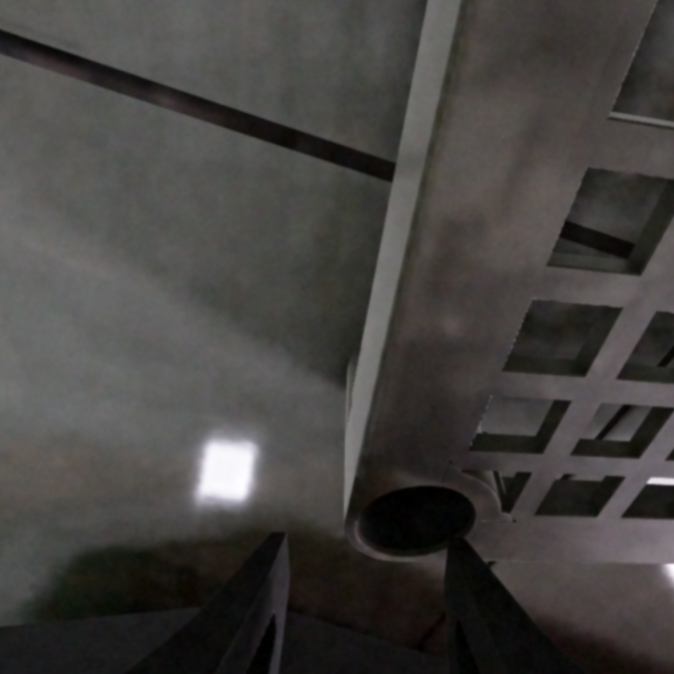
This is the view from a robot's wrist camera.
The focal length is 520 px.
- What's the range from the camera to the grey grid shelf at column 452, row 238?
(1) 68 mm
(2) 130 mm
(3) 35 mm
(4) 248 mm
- (1)
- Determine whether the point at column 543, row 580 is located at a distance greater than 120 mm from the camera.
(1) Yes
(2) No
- (1)
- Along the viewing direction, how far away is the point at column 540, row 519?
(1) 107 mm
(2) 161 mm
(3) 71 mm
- (1)
